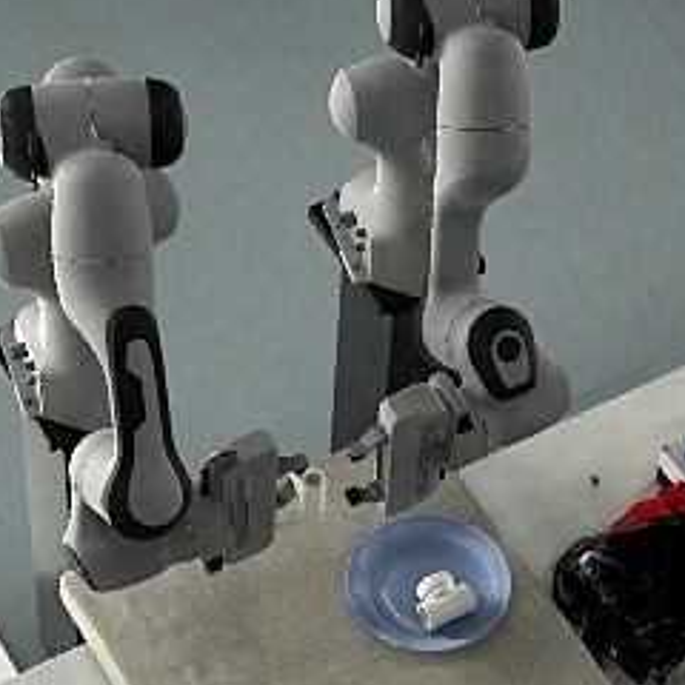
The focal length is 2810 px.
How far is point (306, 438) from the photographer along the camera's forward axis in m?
4.549

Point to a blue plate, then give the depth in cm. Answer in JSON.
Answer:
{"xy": [392, 592], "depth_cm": 344.1}

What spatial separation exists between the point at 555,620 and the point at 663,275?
1.470 meters

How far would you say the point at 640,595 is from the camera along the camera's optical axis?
3.447 meters

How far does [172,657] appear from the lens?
132.88 inches

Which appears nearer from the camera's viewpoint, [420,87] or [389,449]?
[389,449]

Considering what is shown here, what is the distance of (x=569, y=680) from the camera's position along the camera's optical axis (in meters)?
3.375

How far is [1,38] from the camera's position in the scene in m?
5.077

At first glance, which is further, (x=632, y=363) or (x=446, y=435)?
(x=632, y=363)

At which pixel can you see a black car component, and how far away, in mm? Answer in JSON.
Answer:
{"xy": [637, 620], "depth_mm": 3419}

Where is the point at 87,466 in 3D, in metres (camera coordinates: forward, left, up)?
(3.157, 0.286, -0.139)

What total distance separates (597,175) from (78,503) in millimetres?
1963

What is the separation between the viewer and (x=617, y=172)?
4.938 m

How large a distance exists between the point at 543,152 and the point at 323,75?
1.391ft

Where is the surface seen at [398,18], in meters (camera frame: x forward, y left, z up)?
(3.286, -0.065, 0.377)

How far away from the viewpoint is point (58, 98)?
123.37 inches

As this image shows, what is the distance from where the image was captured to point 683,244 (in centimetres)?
484.1

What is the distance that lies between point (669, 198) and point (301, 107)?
26.49 inches

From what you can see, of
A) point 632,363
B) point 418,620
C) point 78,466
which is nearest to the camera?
point 78,466
